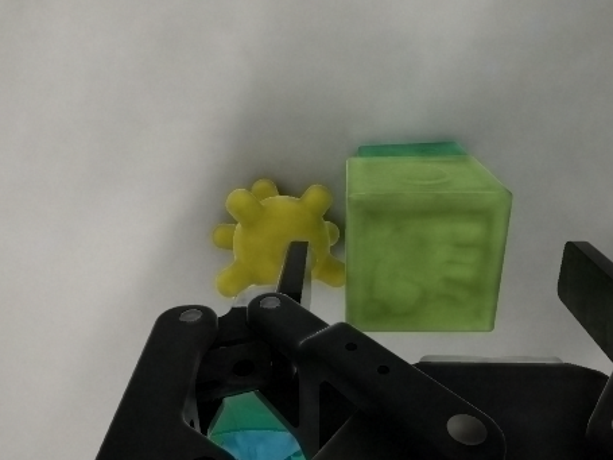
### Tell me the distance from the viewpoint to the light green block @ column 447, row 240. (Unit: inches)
6.1in

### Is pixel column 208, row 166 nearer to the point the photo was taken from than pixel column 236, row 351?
No

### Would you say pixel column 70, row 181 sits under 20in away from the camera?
Yes

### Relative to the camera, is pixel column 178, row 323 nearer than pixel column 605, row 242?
Yes

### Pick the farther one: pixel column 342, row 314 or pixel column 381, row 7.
Pixel column 342, row 314

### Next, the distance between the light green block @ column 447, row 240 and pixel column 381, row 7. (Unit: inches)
5.3in

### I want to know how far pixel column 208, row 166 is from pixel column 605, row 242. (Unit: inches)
9.2in

